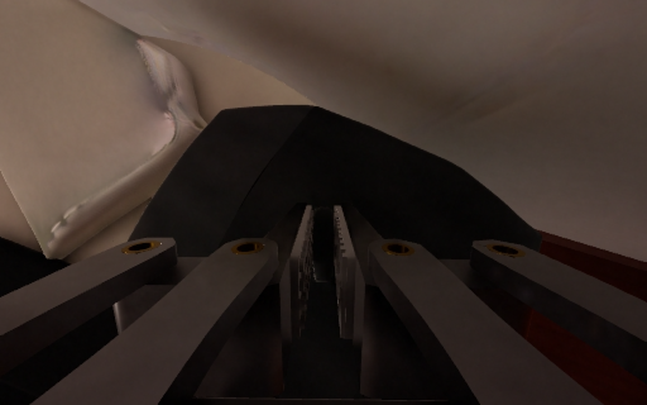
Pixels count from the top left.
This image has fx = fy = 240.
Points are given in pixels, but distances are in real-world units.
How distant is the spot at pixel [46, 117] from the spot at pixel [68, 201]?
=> about 83 millimetres
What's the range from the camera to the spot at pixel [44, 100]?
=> about 221 millimetres
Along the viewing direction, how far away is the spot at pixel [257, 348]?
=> about 43 millimetres
